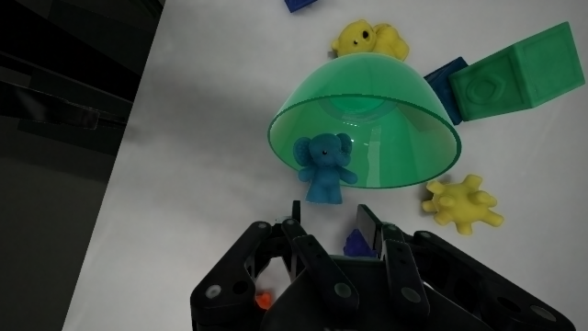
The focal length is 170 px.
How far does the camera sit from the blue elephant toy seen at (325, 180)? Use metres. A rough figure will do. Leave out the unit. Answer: 0.20
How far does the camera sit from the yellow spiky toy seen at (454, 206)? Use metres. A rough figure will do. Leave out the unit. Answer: 0.20
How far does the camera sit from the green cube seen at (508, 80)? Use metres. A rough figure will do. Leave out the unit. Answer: 0.15
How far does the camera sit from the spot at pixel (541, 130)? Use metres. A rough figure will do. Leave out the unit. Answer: 0.27
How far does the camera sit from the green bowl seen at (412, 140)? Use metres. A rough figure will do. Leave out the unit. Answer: 0.17
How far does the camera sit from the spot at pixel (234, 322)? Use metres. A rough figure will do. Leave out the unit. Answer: 0.06
